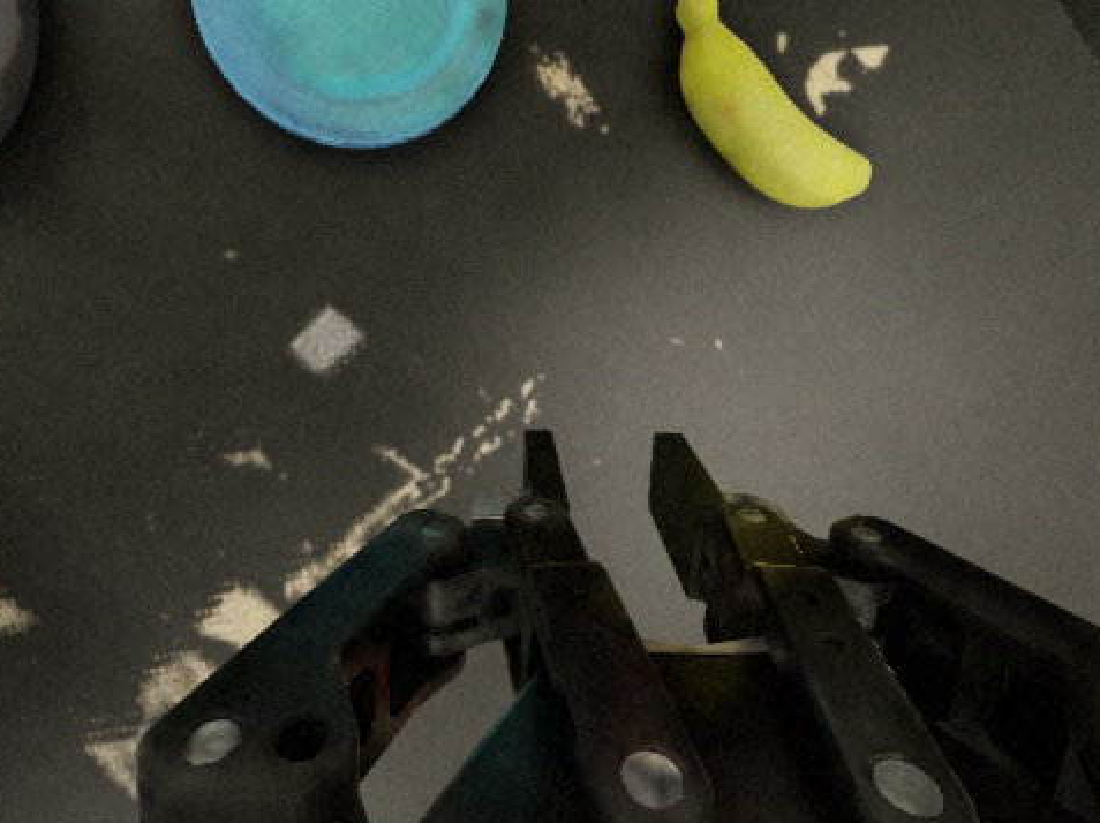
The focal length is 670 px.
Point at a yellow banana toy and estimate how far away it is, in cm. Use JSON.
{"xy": [720, 79], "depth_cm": 22.4}
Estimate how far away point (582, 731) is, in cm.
7.1
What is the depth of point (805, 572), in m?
0.098
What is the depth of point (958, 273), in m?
0.270
